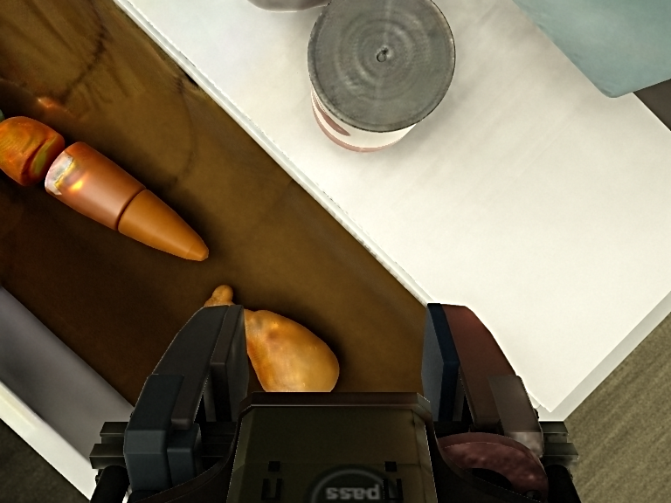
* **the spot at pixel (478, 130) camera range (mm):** 241
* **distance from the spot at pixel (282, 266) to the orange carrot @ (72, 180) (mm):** 124
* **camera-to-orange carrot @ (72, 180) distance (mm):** 334
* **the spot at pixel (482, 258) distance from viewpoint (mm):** 243
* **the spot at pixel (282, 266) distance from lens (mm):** 367
